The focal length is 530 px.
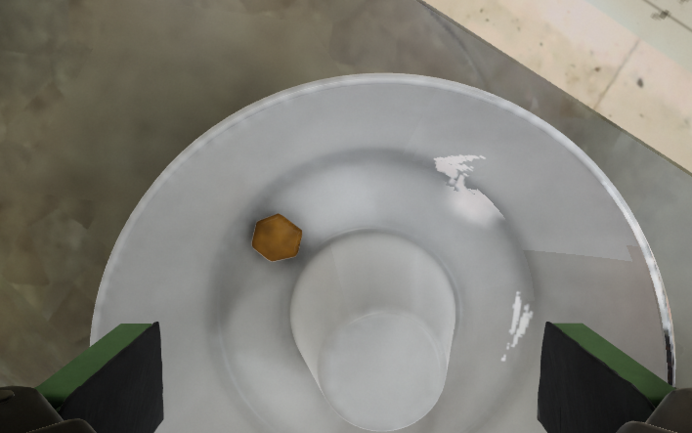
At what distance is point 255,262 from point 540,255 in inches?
4.82

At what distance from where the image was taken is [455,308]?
237 millimetres

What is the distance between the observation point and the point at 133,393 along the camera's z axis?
0.11m

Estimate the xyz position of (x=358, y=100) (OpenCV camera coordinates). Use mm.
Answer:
(4, -38, 173)

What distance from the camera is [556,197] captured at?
0.620ft

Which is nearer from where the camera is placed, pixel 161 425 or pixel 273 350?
pixel 161 425

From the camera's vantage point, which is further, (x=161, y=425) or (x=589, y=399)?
(x=161, y=425)

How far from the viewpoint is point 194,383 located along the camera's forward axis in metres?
0.22

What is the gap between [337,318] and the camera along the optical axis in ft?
0.57

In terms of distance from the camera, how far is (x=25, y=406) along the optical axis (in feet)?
0.25

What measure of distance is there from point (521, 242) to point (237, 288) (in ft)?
0.41

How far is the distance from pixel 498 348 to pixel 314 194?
0.11 m

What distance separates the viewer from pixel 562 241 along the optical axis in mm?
204

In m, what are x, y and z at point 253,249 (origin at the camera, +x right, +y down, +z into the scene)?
(-0.041, 0.015, 0.235)

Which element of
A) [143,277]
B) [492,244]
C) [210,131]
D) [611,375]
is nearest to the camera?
[611,375]

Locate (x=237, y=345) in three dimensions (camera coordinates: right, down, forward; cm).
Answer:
(-4.9, 5.8, 24.0)

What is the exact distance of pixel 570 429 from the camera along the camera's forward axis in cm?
10.6

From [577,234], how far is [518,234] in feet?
0.13

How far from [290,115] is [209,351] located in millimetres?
118

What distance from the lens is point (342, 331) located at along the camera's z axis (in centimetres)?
16.9

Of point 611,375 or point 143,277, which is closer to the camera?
point 611,375

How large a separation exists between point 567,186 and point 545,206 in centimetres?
2.2

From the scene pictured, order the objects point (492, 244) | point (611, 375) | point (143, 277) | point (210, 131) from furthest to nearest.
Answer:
point (492, 244), point (143, 277), point (210, 131), point (611, 375)
